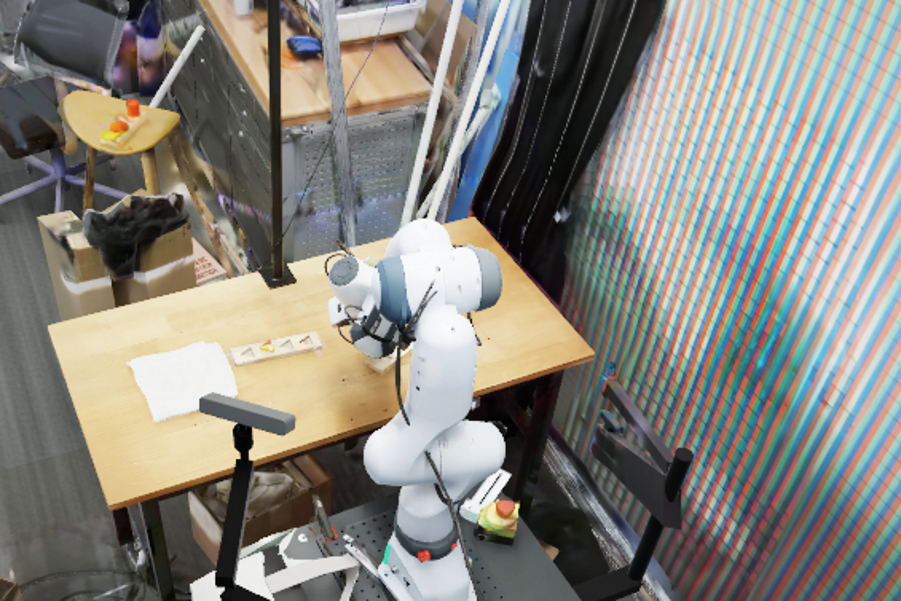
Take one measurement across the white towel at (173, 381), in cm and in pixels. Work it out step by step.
Actual size ≈ 21.3 cm
Opposite edges: (142, 392), (228, 363)
Size in pixels = √((228 - 142)² + (392 - 363)²) = 91 px
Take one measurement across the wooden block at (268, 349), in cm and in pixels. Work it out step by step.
Actual size ≈ 23.6 cm
Opposite edges: (226, 356), (324, 342)
Size in pixels = √((324 - 226)² + (356 - 342)²) = 99 px
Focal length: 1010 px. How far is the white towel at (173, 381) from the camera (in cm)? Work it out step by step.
Distance = focal length × actual size / size in pixels = 1010 × 21.3 / 91 = 236.4 cm
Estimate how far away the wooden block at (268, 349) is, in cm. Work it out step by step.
Distance = focal length × actual size / size in pixels = 1010 × 23.6 / 99 = 240.8 cm
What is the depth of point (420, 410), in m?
1.71
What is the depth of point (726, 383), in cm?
238.5
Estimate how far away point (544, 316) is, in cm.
253.4
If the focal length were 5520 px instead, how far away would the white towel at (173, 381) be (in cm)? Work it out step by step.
Distance = focal length × actual size / size in pixels = 5520 × 21.3 / 91 = 1292.0 cm
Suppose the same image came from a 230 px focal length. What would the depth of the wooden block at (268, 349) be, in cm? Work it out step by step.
Distance = focal length × actual size / size in pixels = 230 × 23.6 / 99 = 54.8 cm
